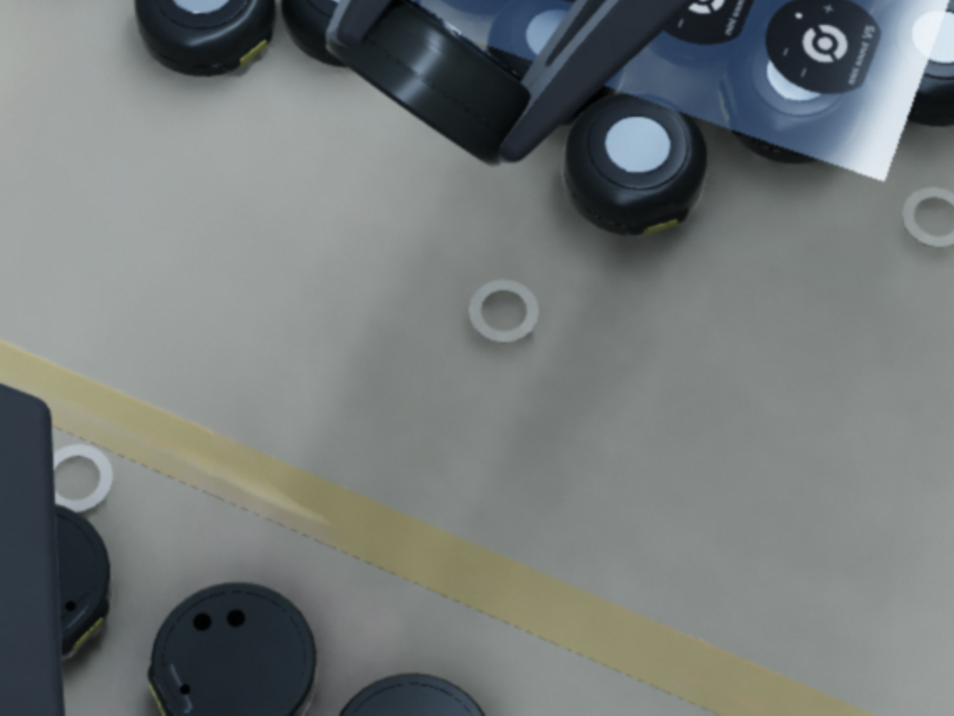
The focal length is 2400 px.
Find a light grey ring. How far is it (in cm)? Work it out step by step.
Position in the image: (531, 321)
Opposite edges: (469, 312), (538, 312)
Size in the image = 538 - 469 = 69 px
Actual size ≈ 1.4 cm
Depth = focal length × actual size / size in the image = 2400 × 1.4 / 69 = 48.7 cm
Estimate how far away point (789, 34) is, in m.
0.499
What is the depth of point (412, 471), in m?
0.464
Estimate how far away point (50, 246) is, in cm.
48.7
